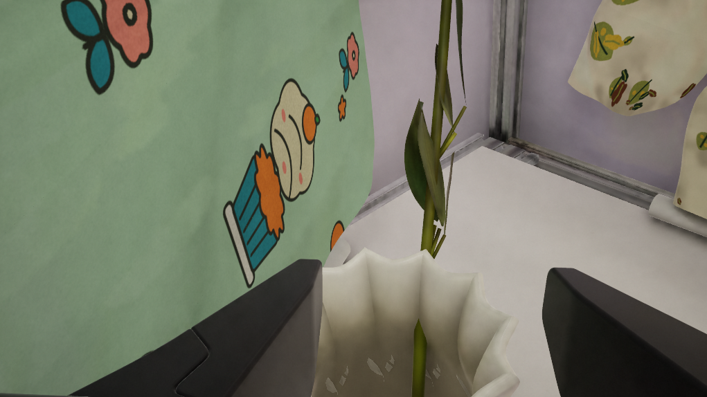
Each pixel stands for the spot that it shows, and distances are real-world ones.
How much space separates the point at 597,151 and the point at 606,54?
0.558 feet

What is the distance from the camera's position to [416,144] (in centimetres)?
18.4

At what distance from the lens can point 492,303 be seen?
0.497 meters

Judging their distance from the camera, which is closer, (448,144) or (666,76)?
(448,144)

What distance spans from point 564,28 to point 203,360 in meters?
0.679

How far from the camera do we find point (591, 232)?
560 mm

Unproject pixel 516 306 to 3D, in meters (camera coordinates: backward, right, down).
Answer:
(-0.492, 0.131, 0.087)

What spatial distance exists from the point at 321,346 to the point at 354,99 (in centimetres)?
28.7

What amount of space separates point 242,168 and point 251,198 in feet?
0.059

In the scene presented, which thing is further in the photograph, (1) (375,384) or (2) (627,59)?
(2) (627,59)

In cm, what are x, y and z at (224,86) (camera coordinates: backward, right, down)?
(-26.6, -5.6, -4.9)

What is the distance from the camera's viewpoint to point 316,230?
0.391 meters

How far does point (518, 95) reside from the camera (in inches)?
29.30

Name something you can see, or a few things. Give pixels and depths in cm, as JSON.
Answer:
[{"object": "artificial flower stem", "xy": [424, 182], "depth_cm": 18.4}]

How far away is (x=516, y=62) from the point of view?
727 mm

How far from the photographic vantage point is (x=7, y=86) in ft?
0.524

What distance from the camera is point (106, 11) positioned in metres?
0.192
